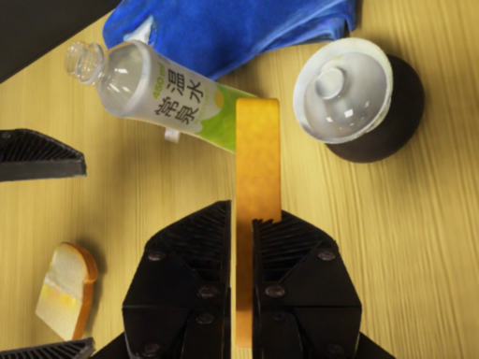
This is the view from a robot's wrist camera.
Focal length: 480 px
To be level with the water bottle seen at (121,86), the gripper must still advance 0.20 m.
From the fingertips, the distance to the white teacup lid seen at (340,81) comes to 0.22 m.
In the left-right direction, the water bottle seen at (121,86) is displaced from the claw by 0.10 m left.
The TCP, moving up or down in the tool frame to center on the water bottle seen at (121,86), needs to go 0.03 m up.
